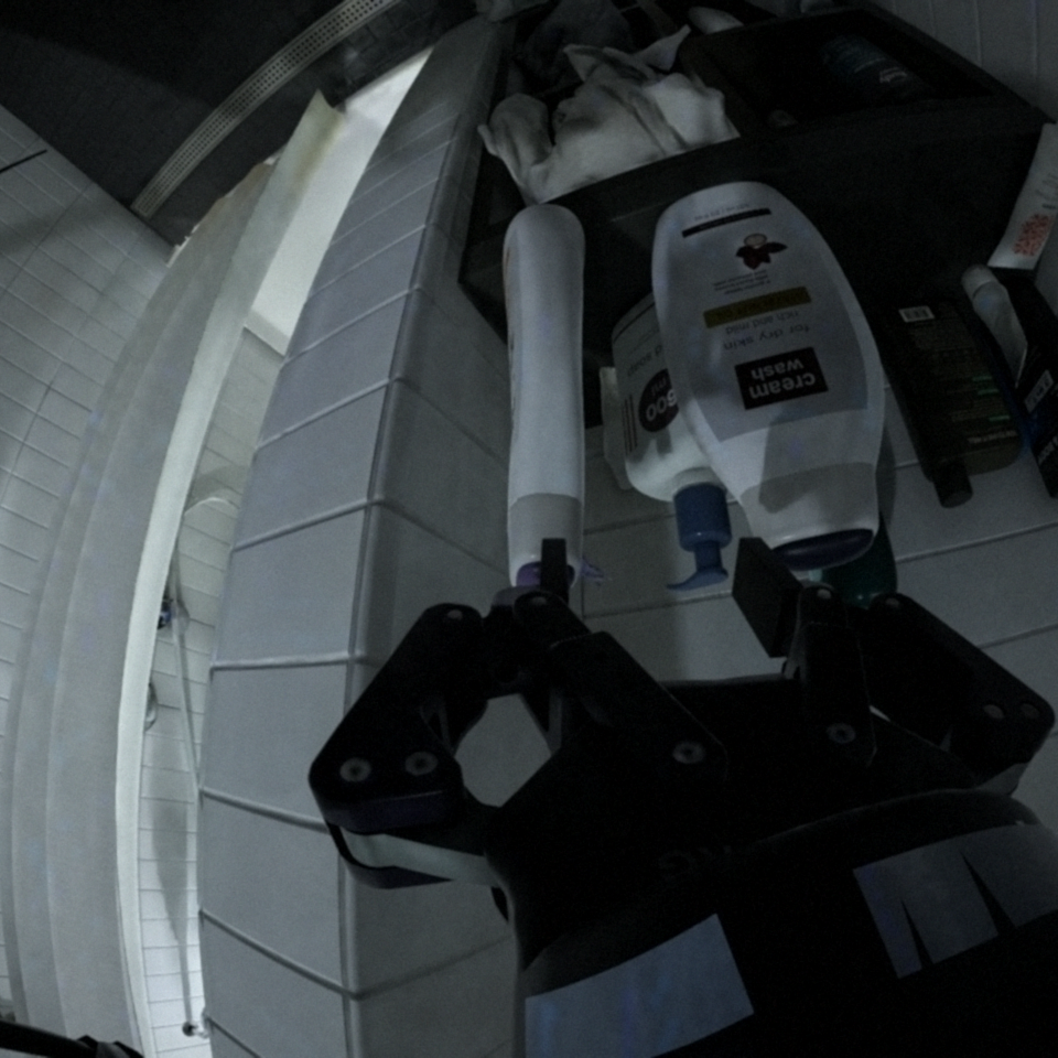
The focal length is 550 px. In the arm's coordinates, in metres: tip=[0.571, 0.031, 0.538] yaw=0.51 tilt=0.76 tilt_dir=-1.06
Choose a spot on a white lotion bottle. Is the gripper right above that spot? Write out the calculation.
White lotion bottle: pixel (548, 257)
Spot straight below the gripper: (576, 52)
Gap right in the picture ≈ -0.031 m
Gap up in the picture ≈ -0.007 m
Picture right, in the arm's axes = (cos(yaw), sin(yaw)) = (cos(0.51), sin(0.51)) = (0.873, 0.488)
Picture up, in the arm's axes = (-sin(yaw), cos(yaw)) = (-0.488, 0.873)
Move = gap right · picture right + gap up · picture up = -0.031 · (0.873, 0.488) + (-0.007) · (-0.488, 0.873) = (-0.024, -0.021) m
Target = tip + move = (0.571, 0.031) + (-0.024, -0.021) = (0.547, 0.010) m
Length of the move = √((-0.024)² + (-0.021)²) = 0.032 m
Lined up (within 0.02 m)? 0.032 ≥ 0.02, so no
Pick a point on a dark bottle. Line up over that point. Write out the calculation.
Dark bottle: pixel (962, 401)
Spot straight below the gripper: (576, 52)
Gap right in the picture ≈ 0.251 m
Gap up in the picture ≈ -0.066 m
Picture right, in the arm's axes = (cos(yaw), sin(yaw)) = (cos(0.51), sin(0.51)) = (0.873, 0.488)
Picture up, in the arm's axes = (-sin(yaw), cos(yaw)) = (-0.488, 0.873)
Move = gap right · picture right + gap up · picture up = 0.251 · (0.873, 0.488) + (-0.066) · (-0.488, 0.873) = (0.251, 0.065) m
Target = tip + move = (0.571, 0.031) + (0.251, 0.065) = (0.822, 0.096) m
Length of the move = √(0.251² + 0.065²) = 0.259 m
Already lined up (within 0.02 m)? 0.259 ≥ 0.02, so no
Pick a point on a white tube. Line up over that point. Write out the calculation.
White tube: pixel (1036, 206)
Spot straight below the gripper: (576, 52)
Gap right in the picture ≈ 0.287 m
Gap up in the picture ≈ 0.059 m, ignoring height (the point only appears below the landing spot because of the viewpoint)
Picture right, in the arm's axes = (cos(yaw), sin(yaw)) = (cos(0.51), sin(0.51)) = (0.873, 0.488)
Picture up, in the arm's axes = (-sin(yaw), cos(yaw)) = (-0.488, 0.873)
Move = gap right · picture right + gap up · picture up = 0.287 · (0.873, 0.488) + 0.059 · (-0.488, 0.873) = (0.222, 0.192) m
Target = tip + move = (0.571, 0.031) + (0.222, 0.192) = (0.793, 0.223) m
Length of the move = √(0.222² + 0.192²) = 0.294 m
Already lined up (within 0.02 m)? 0.294 ≥ 0.02, so no
